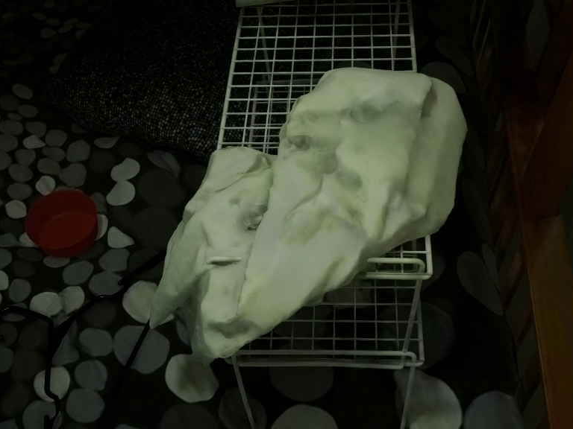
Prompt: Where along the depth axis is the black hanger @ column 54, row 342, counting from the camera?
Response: Roughly 45.1 in from the viewpoint.

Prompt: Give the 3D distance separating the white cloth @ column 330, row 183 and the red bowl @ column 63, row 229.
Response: About 26.4 in.

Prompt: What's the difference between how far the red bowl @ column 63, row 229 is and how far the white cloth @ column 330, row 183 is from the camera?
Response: That's about 20.3 in.

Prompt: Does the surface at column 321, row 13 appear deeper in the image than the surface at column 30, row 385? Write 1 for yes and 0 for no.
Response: 1

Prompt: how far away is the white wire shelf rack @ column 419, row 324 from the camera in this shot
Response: Approximately 38.9 in.

